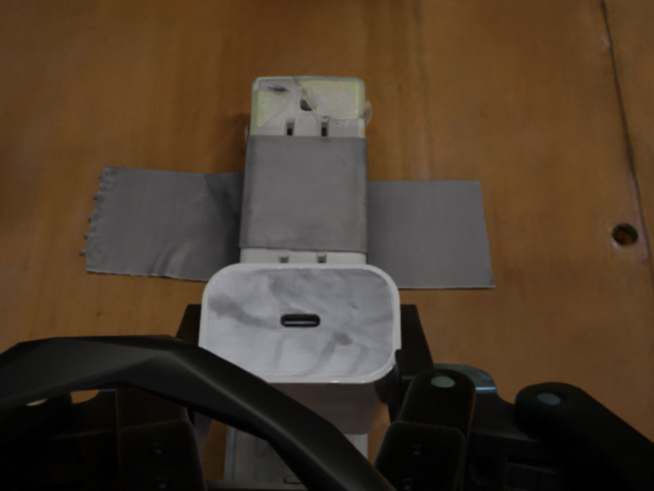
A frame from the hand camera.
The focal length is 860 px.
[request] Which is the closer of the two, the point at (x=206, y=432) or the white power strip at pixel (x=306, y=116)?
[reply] the point at (x=206, y=432)
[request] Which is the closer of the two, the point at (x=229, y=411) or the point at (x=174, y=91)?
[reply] the point at (x=229, y=411)
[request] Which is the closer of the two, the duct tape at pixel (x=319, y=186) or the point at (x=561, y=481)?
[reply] the point at (x=561, y=481)
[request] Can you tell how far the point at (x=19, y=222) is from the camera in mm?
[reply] about 327 mm
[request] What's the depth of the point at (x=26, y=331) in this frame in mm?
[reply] about 305 mm
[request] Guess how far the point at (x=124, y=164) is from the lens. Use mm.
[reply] about 341 mm
